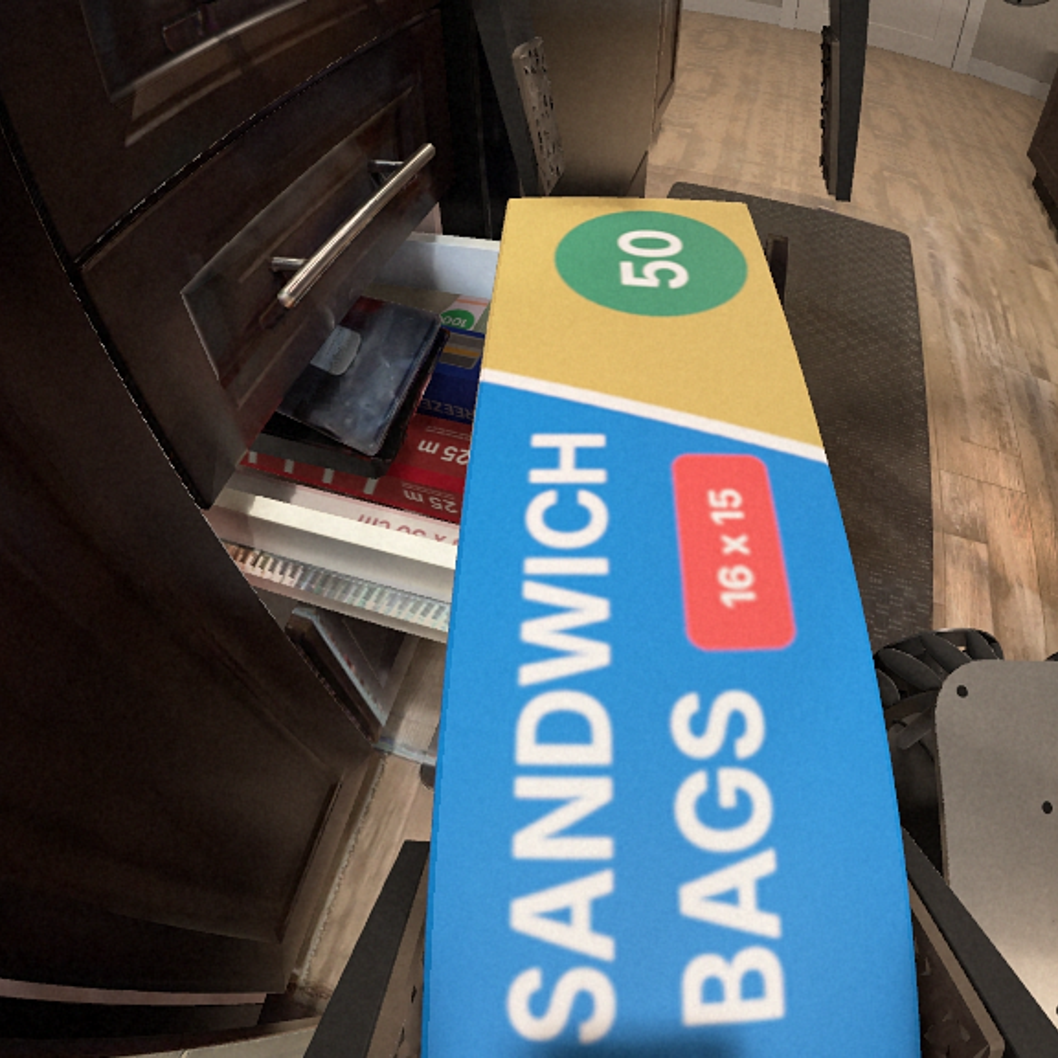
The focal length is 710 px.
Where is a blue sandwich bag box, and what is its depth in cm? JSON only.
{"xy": [697, 632], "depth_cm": 10.1}
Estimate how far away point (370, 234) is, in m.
0.47
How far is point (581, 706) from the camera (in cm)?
9.5
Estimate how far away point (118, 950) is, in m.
0.31
